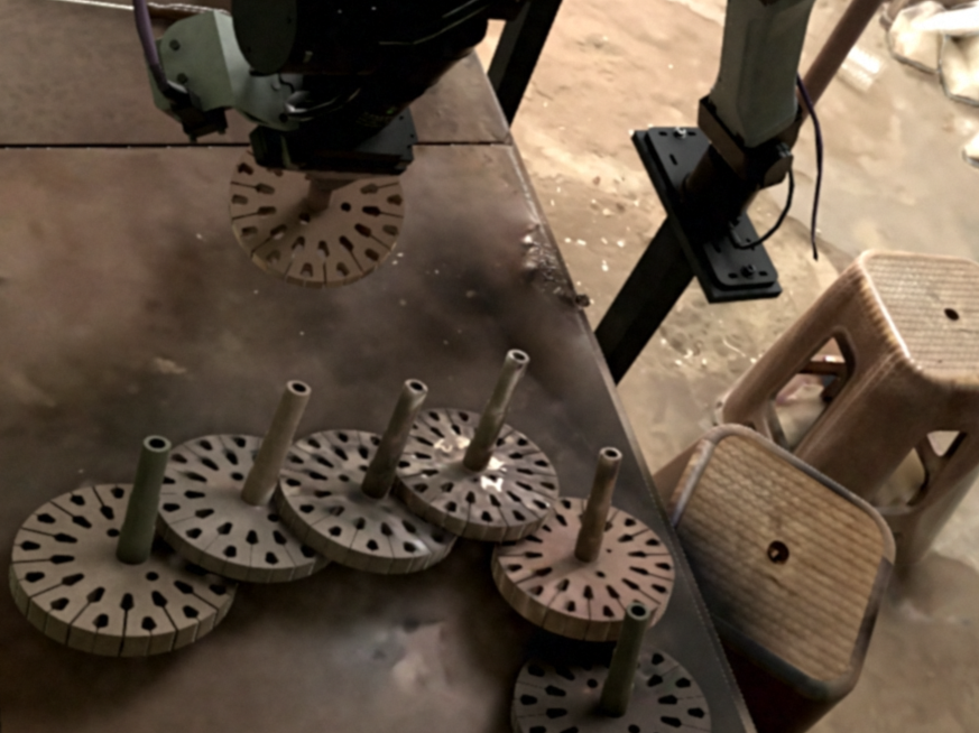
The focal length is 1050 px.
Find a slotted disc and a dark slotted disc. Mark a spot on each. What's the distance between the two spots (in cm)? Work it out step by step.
Slotted disc: pixel (301, 197), depth: about 76.4 cm
Dark slotted disc: pixel (628, 704), depth: about 66.5 cm
Offset in the image plane: about 41.0 cm
Depth offset = 76.4 - 66.5 = 9.9 cm
Distance = sqrt(offset in the image plane^2 + depth offset^2) = sqrt(41.0^2 + 9.9^2) = 42.2 cm
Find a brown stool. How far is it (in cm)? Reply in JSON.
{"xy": [904, 381], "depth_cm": 151.0}
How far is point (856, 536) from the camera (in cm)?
119.4
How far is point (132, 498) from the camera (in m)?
0.60
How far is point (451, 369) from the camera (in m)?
0.83
